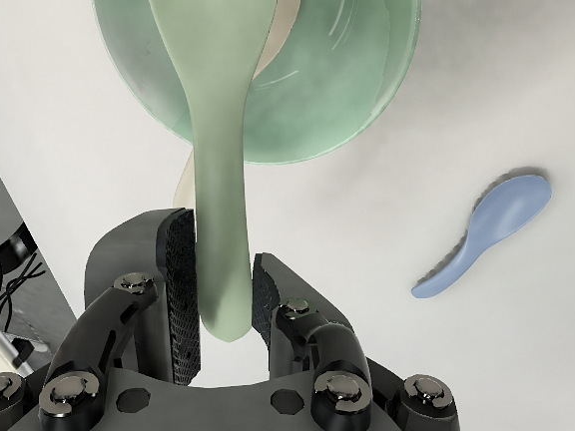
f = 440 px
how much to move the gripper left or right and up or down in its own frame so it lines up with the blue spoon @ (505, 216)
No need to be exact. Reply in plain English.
Shift 19 cm to the right and 4 cm down.

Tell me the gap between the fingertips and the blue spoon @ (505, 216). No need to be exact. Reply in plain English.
Distance from the fingertips to the blue spoon @ (505, 216): 25 cm.

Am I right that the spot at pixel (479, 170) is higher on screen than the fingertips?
Yes.

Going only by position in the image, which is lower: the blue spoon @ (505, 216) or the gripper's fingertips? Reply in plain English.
The gripper's fingertips are lower in the image.

